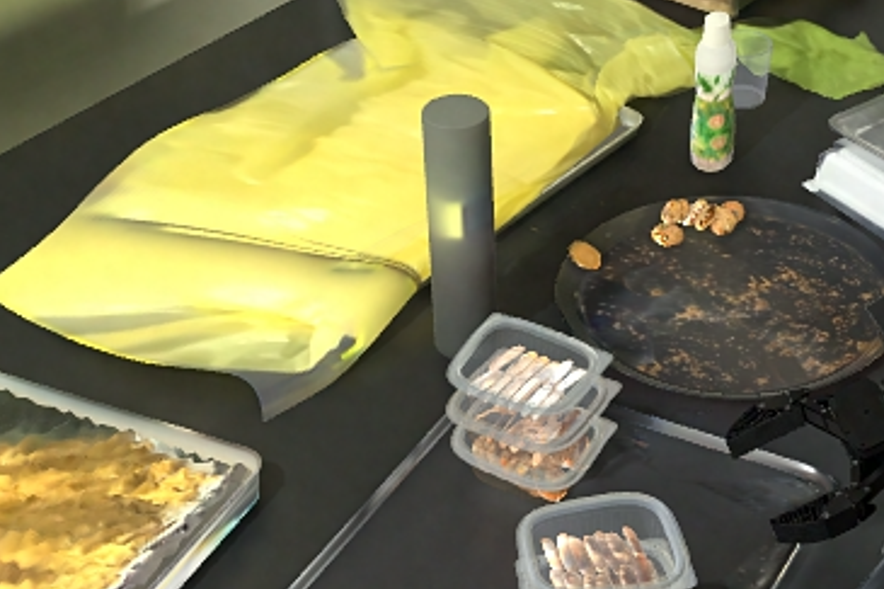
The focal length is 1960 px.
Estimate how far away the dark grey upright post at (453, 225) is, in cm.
211.3
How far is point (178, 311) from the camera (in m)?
2.201
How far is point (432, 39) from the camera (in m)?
2.721
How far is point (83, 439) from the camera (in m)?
2.032
